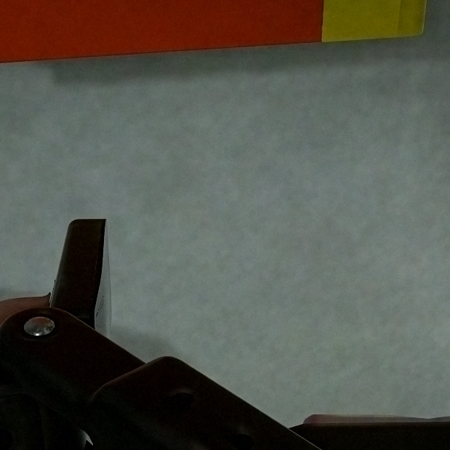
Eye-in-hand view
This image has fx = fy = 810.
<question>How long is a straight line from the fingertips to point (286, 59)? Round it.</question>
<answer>I estimate 12 centimetres.</answer>
